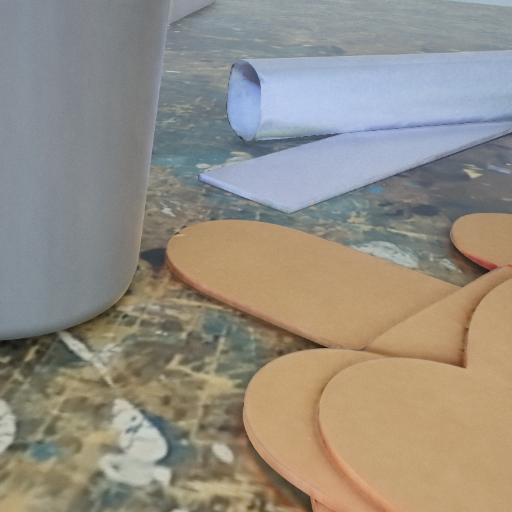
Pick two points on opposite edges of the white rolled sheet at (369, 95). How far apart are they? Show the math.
Real size ≈ 4.1 cm
Opposite edges: (368, 55), (370, 130)
Size in the image = √((370 − 368)² + (130 − 55)²) = 75 px
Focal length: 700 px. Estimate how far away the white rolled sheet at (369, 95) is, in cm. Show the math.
Distance = focal length × real size ÷ size in the image = 700 × 4.1 ÷ 75 = 38.3 cm
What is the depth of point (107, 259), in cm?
21.2
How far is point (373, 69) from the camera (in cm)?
38.6
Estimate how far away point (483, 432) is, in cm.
17.0
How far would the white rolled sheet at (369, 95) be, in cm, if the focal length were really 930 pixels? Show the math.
Distance = focal length × real size ÷ size in the image = 930 × 4.1 ÷ 75 = 50.8 cm
